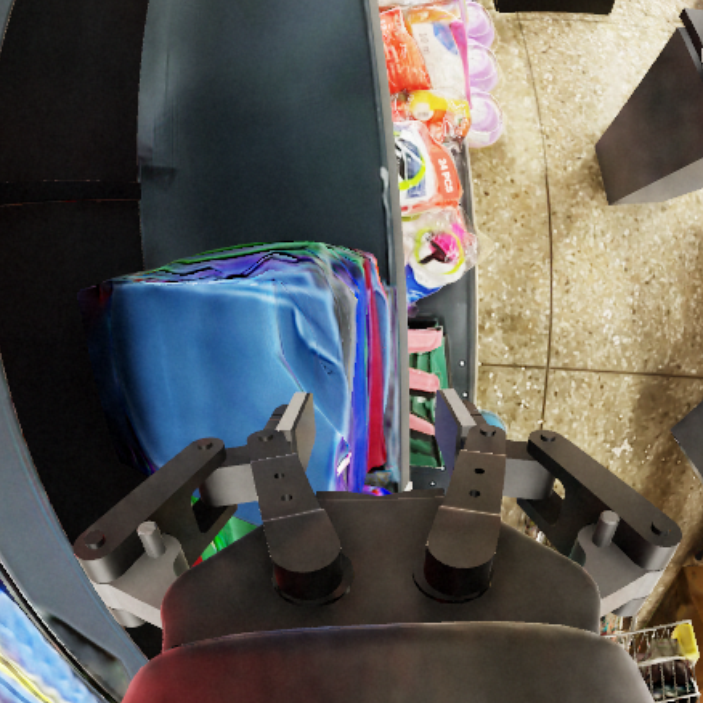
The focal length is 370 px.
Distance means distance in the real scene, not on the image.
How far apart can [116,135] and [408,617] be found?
66.1 cm

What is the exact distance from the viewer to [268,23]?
13.42 inches

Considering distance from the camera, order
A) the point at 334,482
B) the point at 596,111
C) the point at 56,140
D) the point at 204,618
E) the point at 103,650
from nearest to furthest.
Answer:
the point at 204,618 → the point at 103,650 → the point at 334,482 → the point at 56,140 → the point at 596,111

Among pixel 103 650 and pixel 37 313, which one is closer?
pixel 103 650

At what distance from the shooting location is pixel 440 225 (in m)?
0.637

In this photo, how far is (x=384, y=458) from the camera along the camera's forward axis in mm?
393

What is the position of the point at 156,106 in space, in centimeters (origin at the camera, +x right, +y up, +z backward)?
(-29.9, 38.3, -44.0)

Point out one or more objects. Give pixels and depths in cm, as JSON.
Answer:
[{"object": "wire shopping cart", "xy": [682, 628], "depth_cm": 32.2}]

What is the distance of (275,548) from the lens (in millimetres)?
56

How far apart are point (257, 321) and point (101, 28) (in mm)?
612

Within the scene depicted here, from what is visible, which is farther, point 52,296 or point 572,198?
point 572,198

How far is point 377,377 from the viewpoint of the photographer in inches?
14.73

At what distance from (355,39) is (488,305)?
2.133 feet

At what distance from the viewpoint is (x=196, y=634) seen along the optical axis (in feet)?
0.145

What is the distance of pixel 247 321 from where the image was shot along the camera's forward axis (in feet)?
0.873

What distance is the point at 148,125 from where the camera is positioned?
45.5cm

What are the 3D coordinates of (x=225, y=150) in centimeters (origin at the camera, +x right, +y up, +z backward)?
(-15.9, 25.7, -41.1)

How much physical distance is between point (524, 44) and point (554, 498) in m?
1.000
